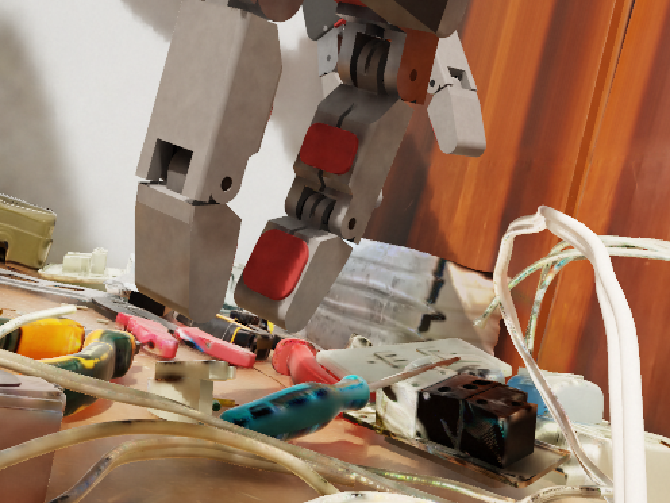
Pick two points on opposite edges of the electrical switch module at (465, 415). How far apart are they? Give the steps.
Actual span ≈ 4.6 cm
Edges: (443, 466), (482, 377)
Span in pixels = √((482 - 443)² + (466 - 377)²) = 97 px
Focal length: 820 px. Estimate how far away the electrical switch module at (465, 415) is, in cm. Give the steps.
Distance = focal length × actual span / span in pixels = 820 × 4.6 / 97 = 38.9 cm
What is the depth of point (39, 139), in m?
0.878
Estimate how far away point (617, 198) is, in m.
0.643
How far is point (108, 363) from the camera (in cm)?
34.7
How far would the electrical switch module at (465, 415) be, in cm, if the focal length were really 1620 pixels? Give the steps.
Distance = focal length × actual span / span in pixels = 1620 × 4.6 / 97 = 76.8 cm
